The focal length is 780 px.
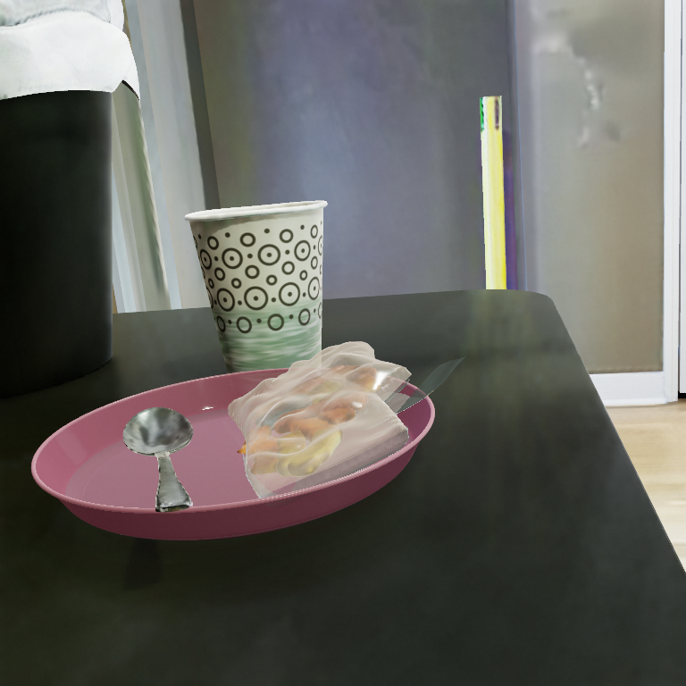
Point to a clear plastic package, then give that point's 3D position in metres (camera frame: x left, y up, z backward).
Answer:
(281,445), at (0.026, -0.044, -0.336)

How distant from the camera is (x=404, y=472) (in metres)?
0.355

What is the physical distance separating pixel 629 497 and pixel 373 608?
121mm

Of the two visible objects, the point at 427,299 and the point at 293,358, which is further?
the point at 427,299

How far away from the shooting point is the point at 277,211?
45.0 cm

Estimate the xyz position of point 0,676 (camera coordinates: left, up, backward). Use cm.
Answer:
(10.3, -10.0, -23.6)

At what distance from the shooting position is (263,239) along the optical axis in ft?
1.494

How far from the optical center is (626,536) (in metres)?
0.280

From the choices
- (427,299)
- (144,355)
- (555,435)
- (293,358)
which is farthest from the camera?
(427,299)

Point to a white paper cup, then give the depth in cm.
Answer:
[285,320], 47.4 cm

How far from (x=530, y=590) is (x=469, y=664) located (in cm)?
4.2

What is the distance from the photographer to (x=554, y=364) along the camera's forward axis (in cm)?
49.8

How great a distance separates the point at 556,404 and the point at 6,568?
28.0 cm

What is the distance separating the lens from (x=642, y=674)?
0.209 m

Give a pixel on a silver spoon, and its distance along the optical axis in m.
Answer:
[146,435], 0.415 m

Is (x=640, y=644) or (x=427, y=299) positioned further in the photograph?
(x=427, y=299)

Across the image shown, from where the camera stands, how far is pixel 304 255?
471 mm

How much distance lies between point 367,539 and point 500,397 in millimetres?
174

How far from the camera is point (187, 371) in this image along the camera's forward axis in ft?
1.883

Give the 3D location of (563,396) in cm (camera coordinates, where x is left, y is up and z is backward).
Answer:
(-12.3, -3.0, -43.7)
